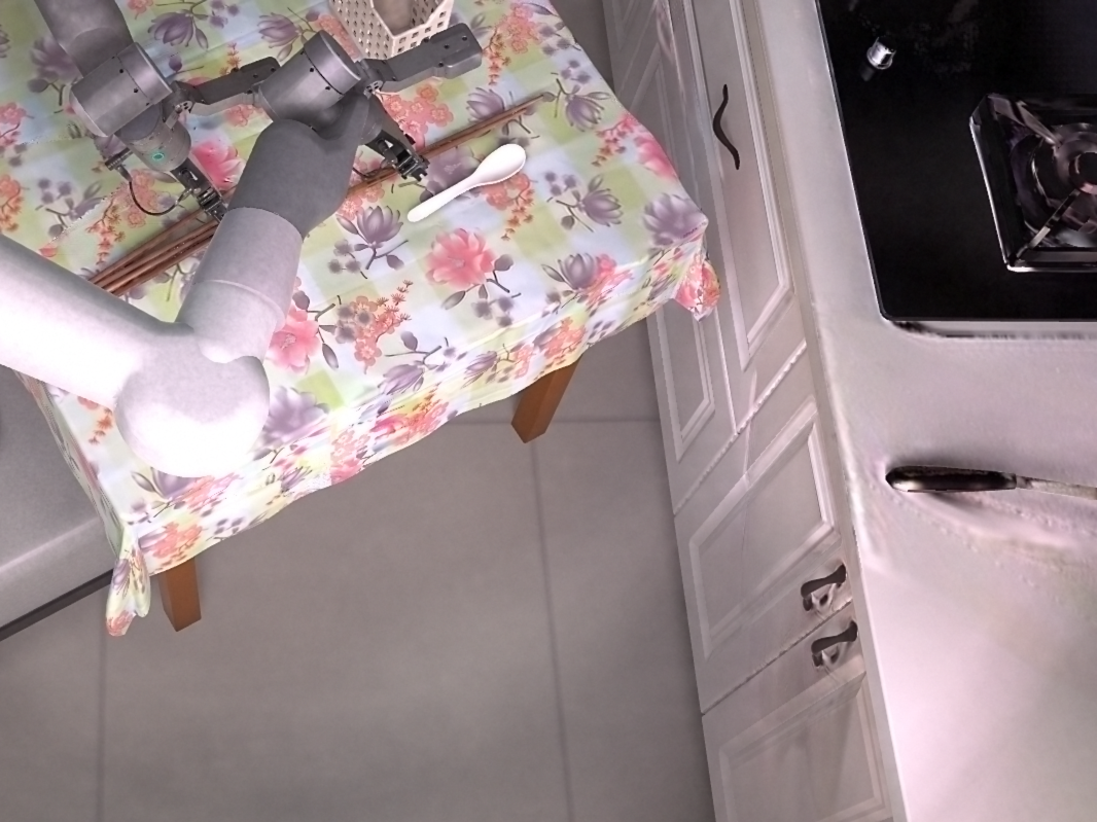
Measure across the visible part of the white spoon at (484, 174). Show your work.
True size: about 16.0 cm
Edges: (416, 221), (523, 149)
Apparent size = sqrt((523 - 416)^2 + (221 - 149)^2) = 129 px
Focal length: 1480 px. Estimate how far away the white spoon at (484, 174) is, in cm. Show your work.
Depth = focal length * true size / apparent size = 1480 * 16.0 / 129 = 183.6 cm
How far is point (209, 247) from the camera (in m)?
1.274
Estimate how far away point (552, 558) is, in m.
2.377
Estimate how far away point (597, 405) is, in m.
2.496
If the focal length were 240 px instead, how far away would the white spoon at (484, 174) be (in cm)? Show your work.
Depth = focal length * true size / apparent size = 240 * 16.0 / 129 = 29.8 cm
